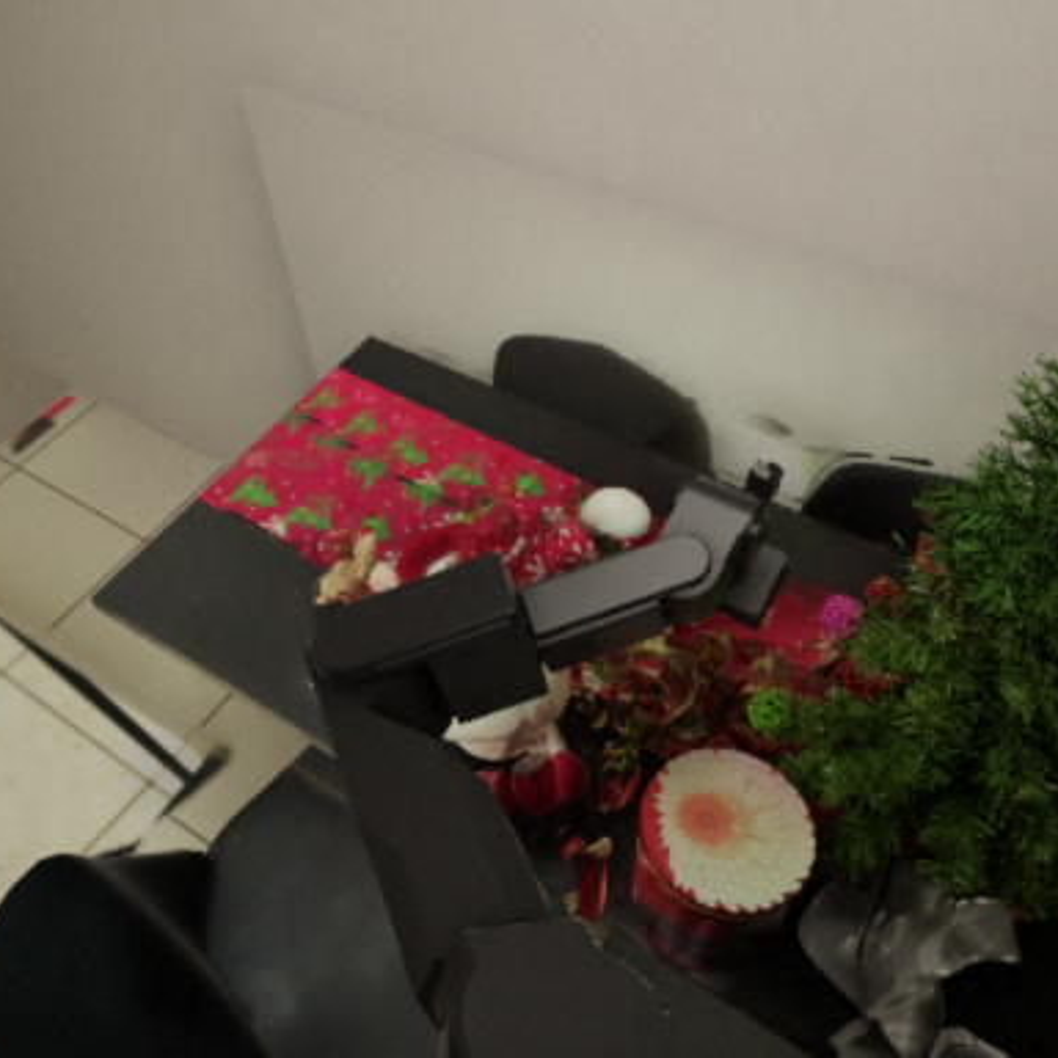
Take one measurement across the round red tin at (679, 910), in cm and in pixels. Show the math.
Physical size ≈ 14.7 cm
Edge pixels: (631, 889), (768, 950)
Size in pixels = √((768 − 631)² + (950 − 889)²) = 150 px
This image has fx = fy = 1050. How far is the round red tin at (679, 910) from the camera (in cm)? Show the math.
Distance from the camera = focal length × physical size / size in pixels = 1050 × 14.7 / 150 = 102.9 cm
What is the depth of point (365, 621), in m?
0.82
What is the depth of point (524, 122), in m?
1.34
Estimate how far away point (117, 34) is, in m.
1.69
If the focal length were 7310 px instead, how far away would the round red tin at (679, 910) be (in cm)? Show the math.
Distance from the camera = focal length × physical size / size in pixels = 7310 × 14.7 / 150 = 716.4 cm
